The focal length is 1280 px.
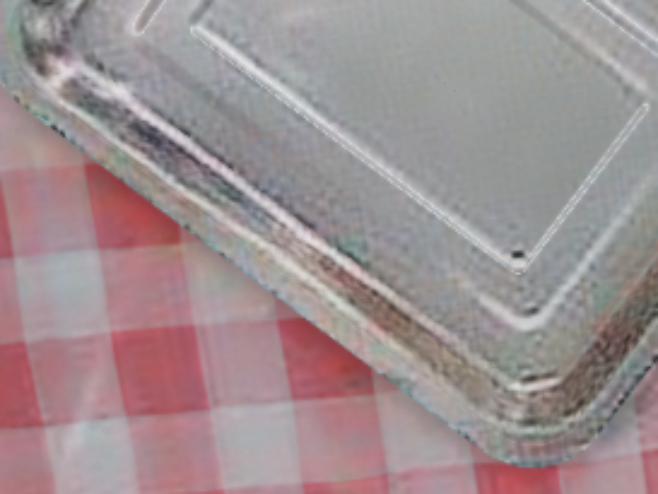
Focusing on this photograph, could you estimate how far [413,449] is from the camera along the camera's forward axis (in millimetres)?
458

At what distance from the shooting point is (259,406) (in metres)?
0.47

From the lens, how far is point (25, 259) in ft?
1.57

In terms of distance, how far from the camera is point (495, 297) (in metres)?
0.45

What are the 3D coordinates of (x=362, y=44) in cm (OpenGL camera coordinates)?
(1.2, 7.0, -44.9)

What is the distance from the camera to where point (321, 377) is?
0.46 m

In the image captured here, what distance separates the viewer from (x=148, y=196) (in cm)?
45.1

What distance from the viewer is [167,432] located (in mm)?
475

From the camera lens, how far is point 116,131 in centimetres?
45.6

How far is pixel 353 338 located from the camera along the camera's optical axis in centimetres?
44.2
